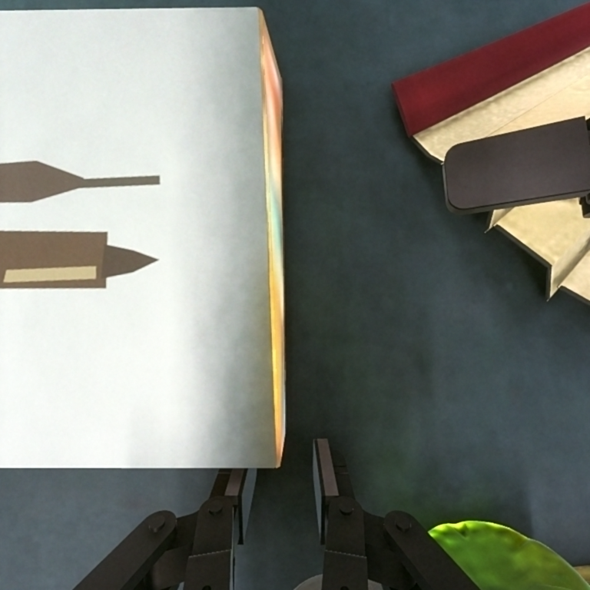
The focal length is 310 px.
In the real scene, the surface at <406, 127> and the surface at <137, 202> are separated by 148 millimeters, point to point.
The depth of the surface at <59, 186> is 134 millimeters.
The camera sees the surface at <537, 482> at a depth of 161 millimeters.
